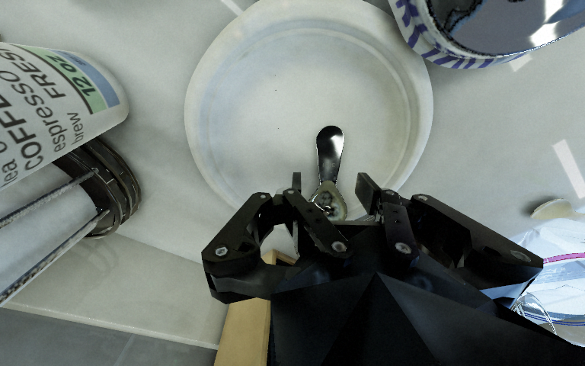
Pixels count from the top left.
Compare the metal paper towel holder at pixel (77, 166) with the point at (351, 229): which one is closer to the camera?
Answer:
The point at (351, 229)
Calculate the distance from the metal scoop at pixel (331, 139) to the point at (99, 287).
Answer:
0.347 m
What's the as-the-crow-flies distance from the metal paper towel holder at pixel (77, 166) to the patterned bowl at pixel (400, 15)?
Answer:
0.292 m
camera to the spoon at pixel (557, 209) distance pls
Answer:
0.234 m
